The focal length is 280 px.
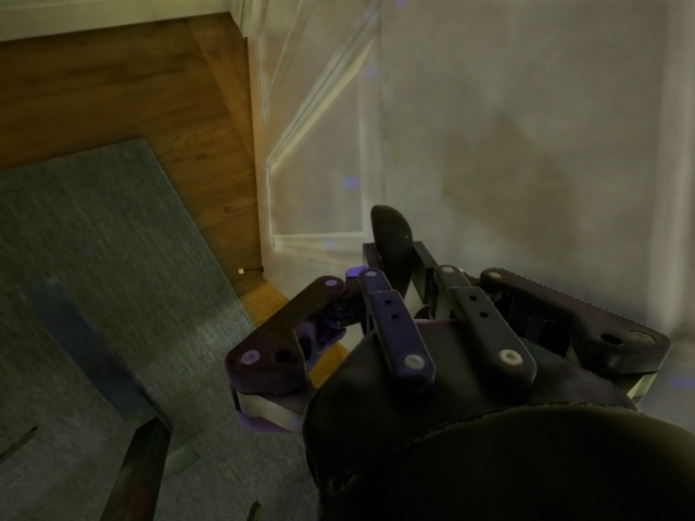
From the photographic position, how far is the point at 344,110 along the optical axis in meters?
0.315

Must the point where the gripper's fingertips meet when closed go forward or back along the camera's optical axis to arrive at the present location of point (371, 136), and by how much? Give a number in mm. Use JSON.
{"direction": "forward", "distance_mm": 106}

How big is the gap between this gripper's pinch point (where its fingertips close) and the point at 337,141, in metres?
0.222

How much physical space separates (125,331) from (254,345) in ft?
3.373

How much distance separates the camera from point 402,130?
22.4cm

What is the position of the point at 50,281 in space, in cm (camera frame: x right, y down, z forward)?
(-74.7, 5.3, 71.4)

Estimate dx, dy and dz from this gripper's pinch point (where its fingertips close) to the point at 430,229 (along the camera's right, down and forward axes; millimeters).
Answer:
(33, -21, 31)

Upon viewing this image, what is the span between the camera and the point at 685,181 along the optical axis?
9.5cm

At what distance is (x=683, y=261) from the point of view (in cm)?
9.7

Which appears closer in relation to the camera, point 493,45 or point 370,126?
point 493,45

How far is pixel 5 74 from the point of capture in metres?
0.724

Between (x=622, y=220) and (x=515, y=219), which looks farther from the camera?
(x=515, y=219)

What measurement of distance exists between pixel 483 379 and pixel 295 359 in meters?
0.052

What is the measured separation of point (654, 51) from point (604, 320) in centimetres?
9.3

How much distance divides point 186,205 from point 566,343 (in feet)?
3.367

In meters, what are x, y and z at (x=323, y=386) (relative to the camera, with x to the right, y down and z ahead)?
(-0.007, 0.034, 0.077)

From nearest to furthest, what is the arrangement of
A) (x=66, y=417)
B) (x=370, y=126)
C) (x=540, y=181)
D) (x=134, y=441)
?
(x=540, y=181) → (x=370, y=126) → (x=134, y=441) → (x=66, y=417)

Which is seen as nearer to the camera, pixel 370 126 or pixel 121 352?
pixel 370 126

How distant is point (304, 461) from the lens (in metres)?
1.145

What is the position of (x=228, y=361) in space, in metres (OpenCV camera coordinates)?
(-0.034, 0.029, 0.082)

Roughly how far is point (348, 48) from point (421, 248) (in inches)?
10.76

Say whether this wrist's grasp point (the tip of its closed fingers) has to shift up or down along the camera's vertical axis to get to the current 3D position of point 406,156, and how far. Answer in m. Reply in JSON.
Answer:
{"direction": "up", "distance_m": 0.079}

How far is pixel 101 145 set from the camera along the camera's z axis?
81.3 cm

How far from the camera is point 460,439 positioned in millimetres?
39

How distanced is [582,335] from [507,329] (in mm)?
27

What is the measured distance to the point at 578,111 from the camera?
0.118m

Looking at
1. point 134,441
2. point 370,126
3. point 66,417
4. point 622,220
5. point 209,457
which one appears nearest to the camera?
point 622,220
